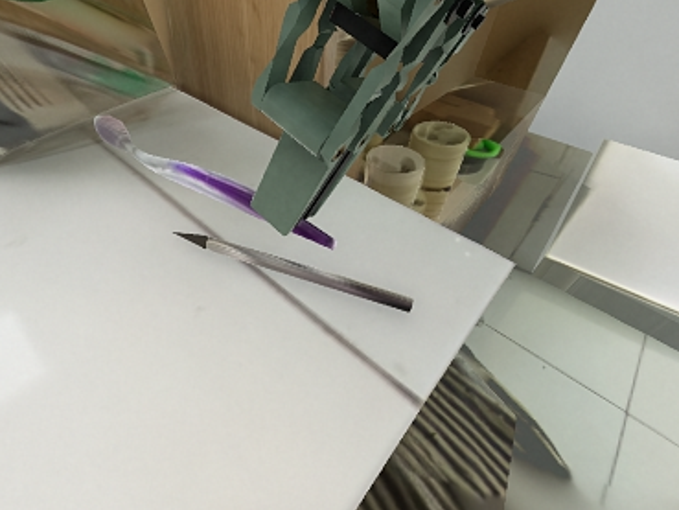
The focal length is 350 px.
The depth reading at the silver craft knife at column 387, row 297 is 18.7cm.
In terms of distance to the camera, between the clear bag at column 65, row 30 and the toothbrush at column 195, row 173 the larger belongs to the clear bag.
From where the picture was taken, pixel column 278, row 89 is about 9.7cm away.
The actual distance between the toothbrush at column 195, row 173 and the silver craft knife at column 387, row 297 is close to 11.9cm.
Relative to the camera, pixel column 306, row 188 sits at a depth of 13.4cm.
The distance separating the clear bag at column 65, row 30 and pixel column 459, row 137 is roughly 61.1cm.
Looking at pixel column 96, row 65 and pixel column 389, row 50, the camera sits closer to pixel column 389, row 50.
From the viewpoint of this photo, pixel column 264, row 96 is 9.8cm away.
